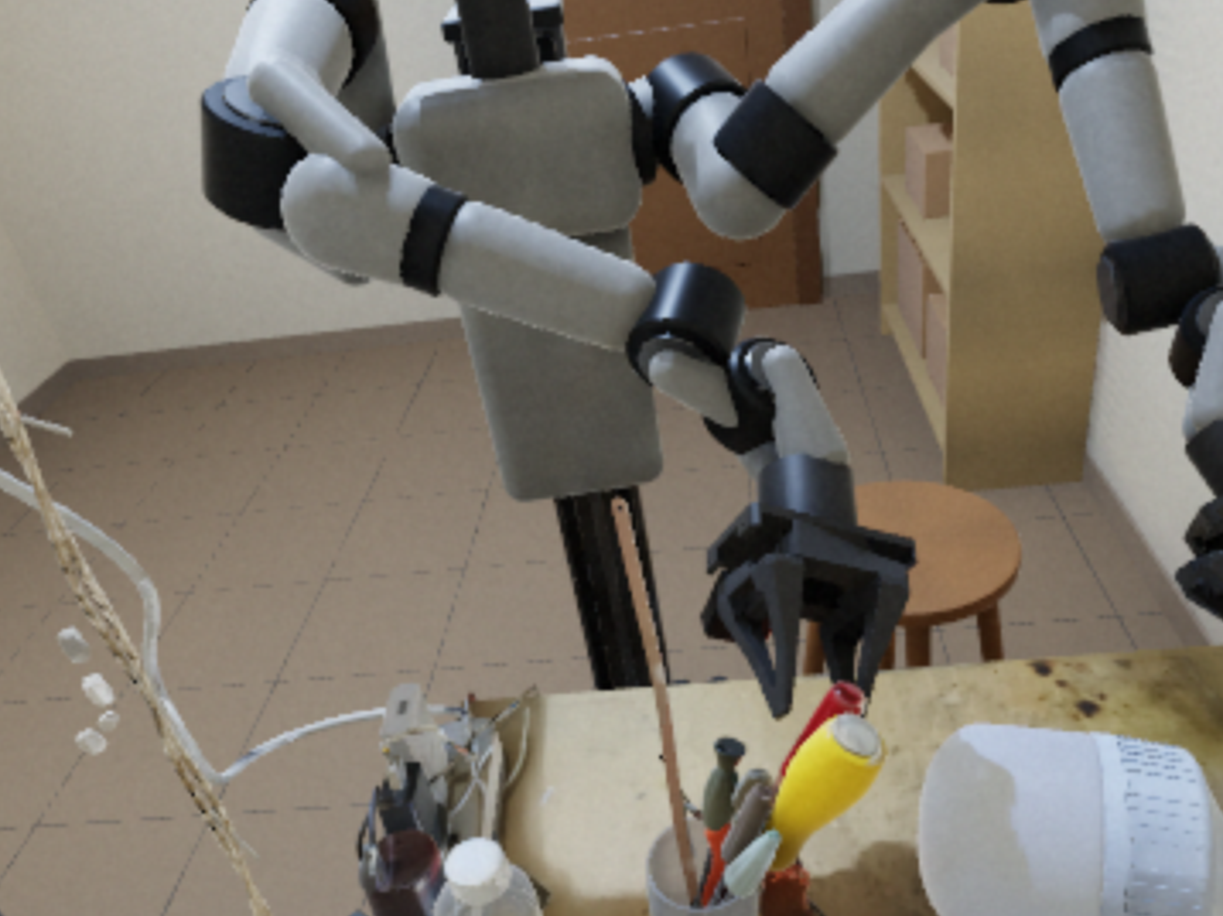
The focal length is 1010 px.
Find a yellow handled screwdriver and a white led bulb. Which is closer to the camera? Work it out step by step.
Yellow handled screwdriver: at (855, 757), depth ~ 45.3 cm
White led bulb: at (1002, 825), depth ~ 54.6 cm
Compare the depths: 45.3 < 54.6
Answer: yellow handled screwdriver
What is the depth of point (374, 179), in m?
0.582
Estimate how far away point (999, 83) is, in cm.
181.7
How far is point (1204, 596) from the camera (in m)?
0.606
